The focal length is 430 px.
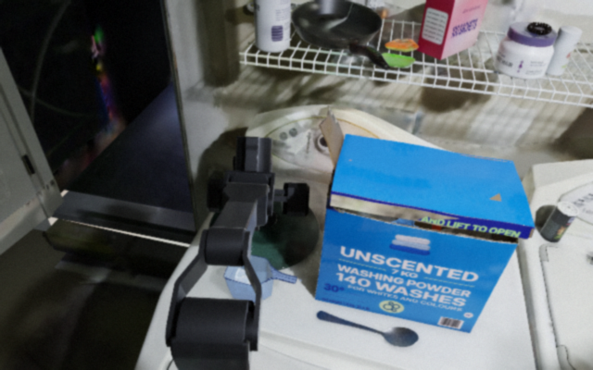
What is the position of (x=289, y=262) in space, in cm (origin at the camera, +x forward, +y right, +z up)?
(88.4, -1.4, -15.8)

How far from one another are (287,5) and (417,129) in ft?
2.026

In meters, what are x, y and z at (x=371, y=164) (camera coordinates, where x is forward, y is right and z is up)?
(0.691, 0.119, 0.033)

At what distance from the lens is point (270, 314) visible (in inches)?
31.48

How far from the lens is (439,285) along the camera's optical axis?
0.714 metres

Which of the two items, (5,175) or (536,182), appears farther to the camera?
(5,175)

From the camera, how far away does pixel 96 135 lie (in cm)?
236.0

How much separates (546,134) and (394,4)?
581 millimetres

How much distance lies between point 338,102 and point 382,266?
0.725 m

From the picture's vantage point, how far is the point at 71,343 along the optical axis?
5.523ft

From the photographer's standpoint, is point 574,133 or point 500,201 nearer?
point 500,201

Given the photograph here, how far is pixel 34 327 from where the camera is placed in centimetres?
172.7

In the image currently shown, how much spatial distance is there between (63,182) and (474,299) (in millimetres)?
2061

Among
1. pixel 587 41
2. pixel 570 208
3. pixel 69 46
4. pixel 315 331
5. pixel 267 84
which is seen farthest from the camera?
pixel 69 46

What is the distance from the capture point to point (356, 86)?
128.3 centimetres

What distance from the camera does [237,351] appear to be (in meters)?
0.378

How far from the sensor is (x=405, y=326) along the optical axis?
790 millimetres
